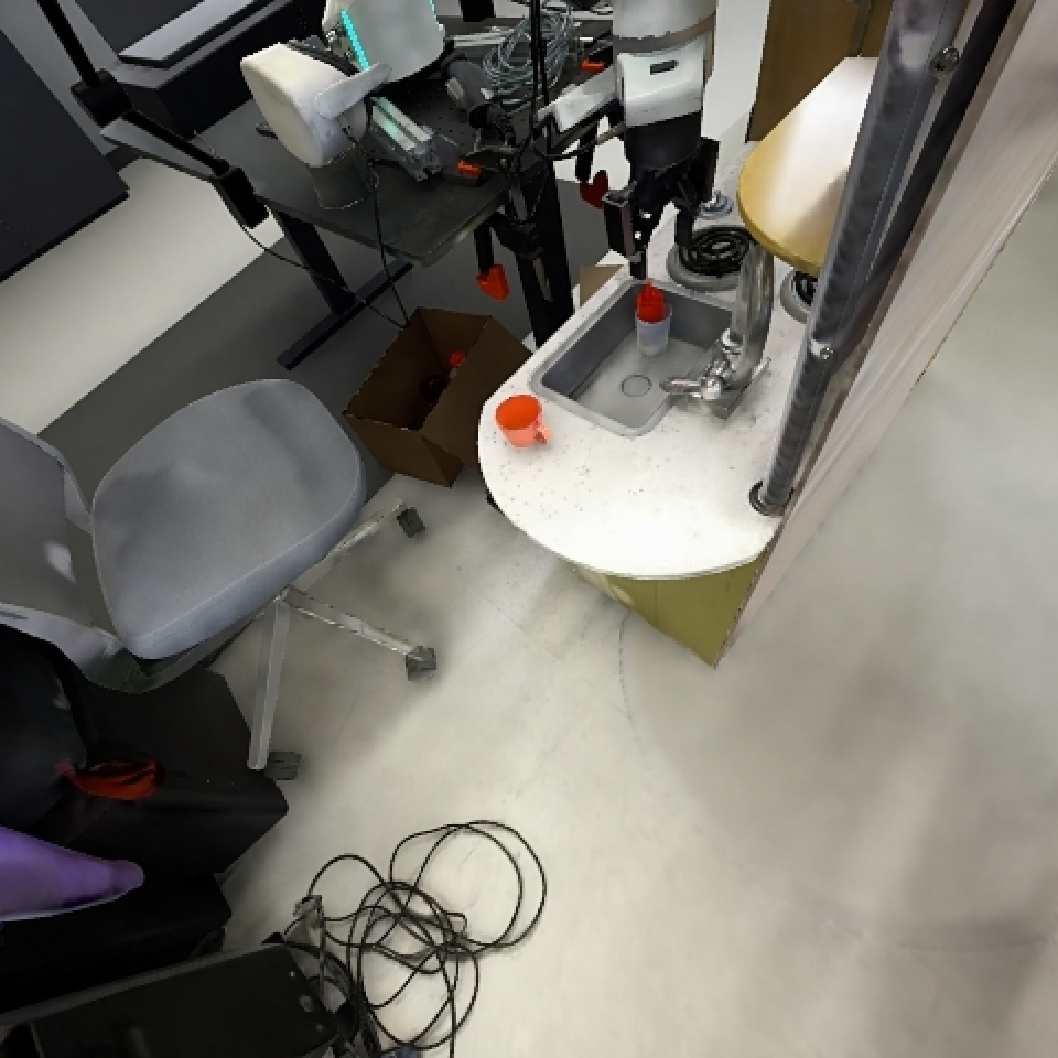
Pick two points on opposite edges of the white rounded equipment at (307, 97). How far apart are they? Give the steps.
Real span ≈ 17.6 cm
Endpoints: (242, 71), (370, 122)
Span in pixels = √((370 - 242)² + (122 - 71)²) = 138 px
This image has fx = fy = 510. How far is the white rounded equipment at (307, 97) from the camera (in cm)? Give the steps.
Distance = focal length · real span / span in pixels = 510 · 17.6 / 138 = 65.0 cm
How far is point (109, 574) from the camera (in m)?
0.810
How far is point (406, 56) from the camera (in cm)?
75.5
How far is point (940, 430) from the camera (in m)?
1.111
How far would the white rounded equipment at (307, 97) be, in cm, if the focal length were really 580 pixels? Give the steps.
Distance = focal length · real span / span in pixels = 580 · 17.6 / 138 = 74.0 cm
